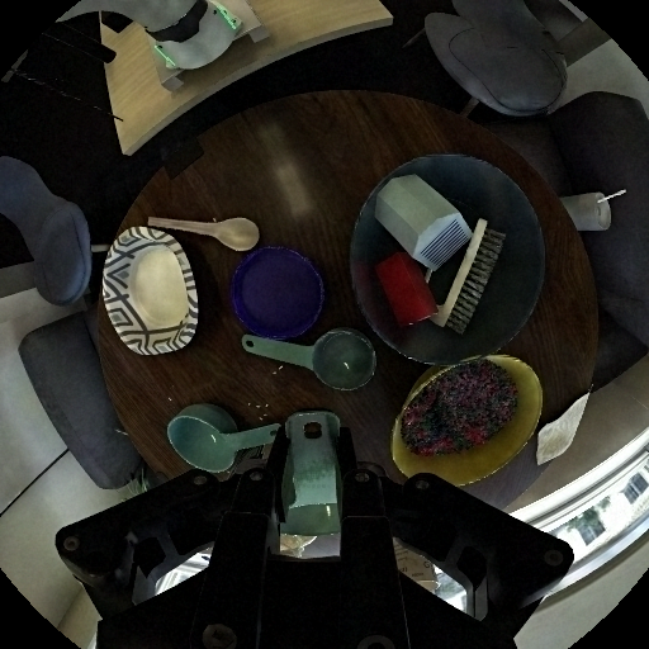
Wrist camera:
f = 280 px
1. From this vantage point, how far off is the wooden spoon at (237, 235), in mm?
268 mm
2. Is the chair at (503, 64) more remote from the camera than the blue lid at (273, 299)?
yes
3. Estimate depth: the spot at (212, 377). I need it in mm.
326 mm
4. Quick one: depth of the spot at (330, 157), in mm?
238 mm
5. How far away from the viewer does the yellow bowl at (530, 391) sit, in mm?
238 mm
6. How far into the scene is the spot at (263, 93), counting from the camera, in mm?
544 mm
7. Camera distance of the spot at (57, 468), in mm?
876 mm
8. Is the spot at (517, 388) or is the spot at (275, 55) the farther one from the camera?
the spot at (275, 55)
